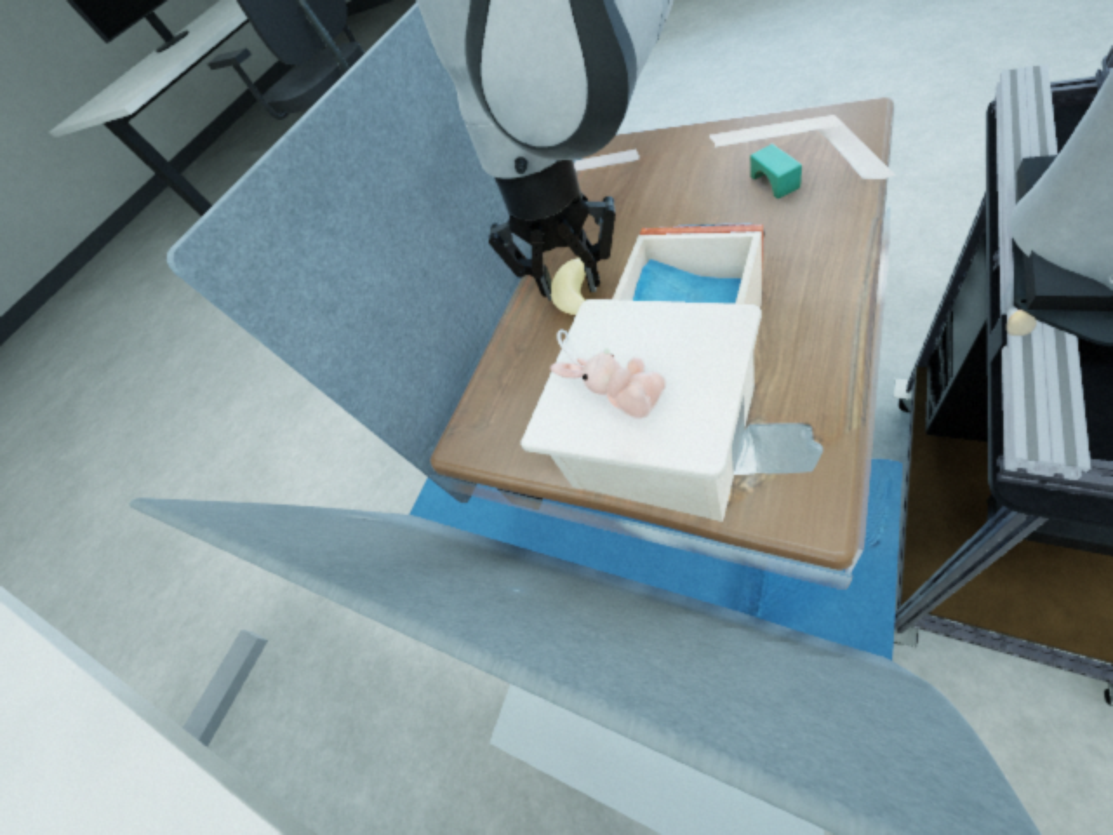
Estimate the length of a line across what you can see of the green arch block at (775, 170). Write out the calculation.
True size ≈ 6.8 cm
Endpoints: (753, 153), (797, 188)
Size in the image = √((797 - 753)² + (188 - 153)²) = 56 px
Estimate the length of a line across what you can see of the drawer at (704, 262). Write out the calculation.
True size ≈ 11.8 cm
Endpoints: (628, 259), (761, 265)
Size in the image = √((761 - 628)² + (265 - 259)²) = 133 px
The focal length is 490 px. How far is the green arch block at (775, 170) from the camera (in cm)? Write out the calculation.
Distance from the camera = focal length × true size / size in the image = 490 × 6.8 / 56 = 59.5 cm
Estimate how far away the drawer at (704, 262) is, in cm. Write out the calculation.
Distance from the camera = focal length × true size / size in the image = 490 × 11.8 / 133 = 43.5 cm
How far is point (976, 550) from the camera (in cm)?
47.3
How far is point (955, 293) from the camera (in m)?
0.78
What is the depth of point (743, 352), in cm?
35.0
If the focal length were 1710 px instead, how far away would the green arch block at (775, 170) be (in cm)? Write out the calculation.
Distance from the camera = focal length × true size / size in the image = 1710 × 6.8 / 56 = 207.6 cm
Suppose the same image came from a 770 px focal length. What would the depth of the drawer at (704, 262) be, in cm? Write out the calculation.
Distance from the camera = focal length × true size / size in the image = 770 × 11.8 / 133 = 68.3 cm
